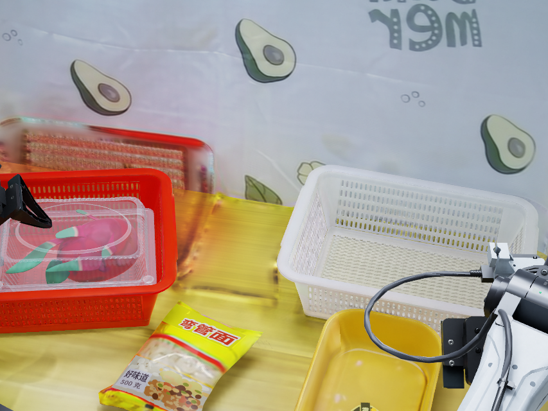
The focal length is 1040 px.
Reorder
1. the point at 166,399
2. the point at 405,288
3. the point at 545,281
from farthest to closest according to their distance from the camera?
the point at 405,288 > the point at 166,399 > the point at 545,281

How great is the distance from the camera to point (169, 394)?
127.6 centimetres

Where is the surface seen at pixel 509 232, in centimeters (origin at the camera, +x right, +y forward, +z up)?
(33.9, 149.8, -3.9)

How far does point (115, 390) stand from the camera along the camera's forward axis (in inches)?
50.98

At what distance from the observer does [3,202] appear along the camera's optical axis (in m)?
1.333

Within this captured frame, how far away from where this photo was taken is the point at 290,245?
1.397m

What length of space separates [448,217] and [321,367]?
0.324m

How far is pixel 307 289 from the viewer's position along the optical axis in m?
1.385

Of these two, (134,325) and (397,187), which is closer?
(134,325)

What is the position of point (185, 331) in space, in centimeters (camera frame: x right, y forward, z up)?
(-11.3, 133.5, -16.3)

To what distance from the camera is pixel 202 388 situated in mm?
1289

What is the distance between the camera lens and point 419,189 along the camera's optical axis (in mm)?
1505

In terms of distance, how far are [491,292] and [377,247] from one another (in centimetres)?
68.3

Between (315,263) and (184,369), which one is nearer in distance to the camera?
(184,369)

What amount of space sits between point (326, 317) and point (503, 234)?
293 millimetres

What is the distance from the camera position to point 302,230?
1.439m

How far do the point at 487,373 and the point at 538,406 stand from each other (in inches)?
1.92
